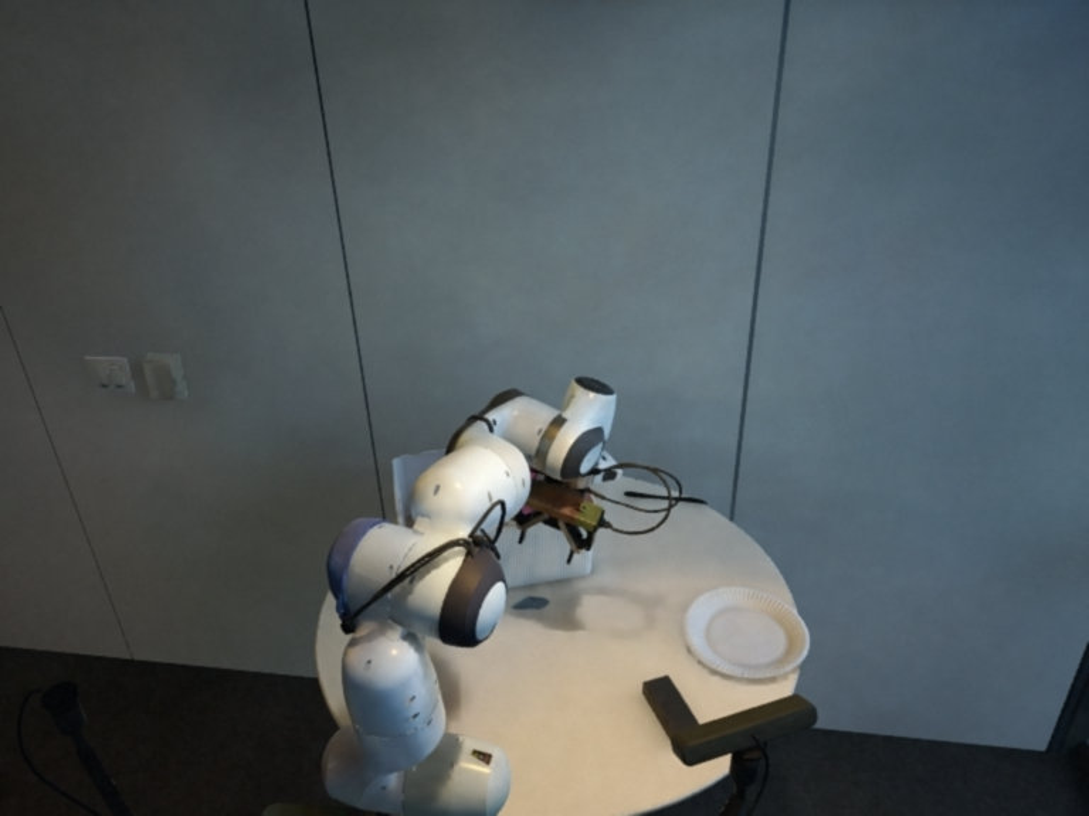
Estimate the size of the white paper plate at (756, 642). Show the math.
Actual size ~ 22.6 cm
Opposite edges: (683, 632), (807, 632)
Size in the image = 807 - 683 = 124 px
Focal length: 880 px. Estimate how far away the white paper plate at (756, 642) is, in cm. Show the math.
Depth = focal length * actual size / size in the image = 880 * 22.6 / 124 = 160.4 cm
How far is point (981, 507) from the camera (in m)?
2.235
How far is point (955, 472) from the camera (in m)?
2.193
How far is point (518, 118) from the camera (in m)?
1.897
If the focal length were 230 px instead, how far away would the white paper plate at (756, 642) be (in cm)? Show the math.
Depth = focal length * actual size / size in the image = 230 * 22.6 / 124 = 41.9 cm
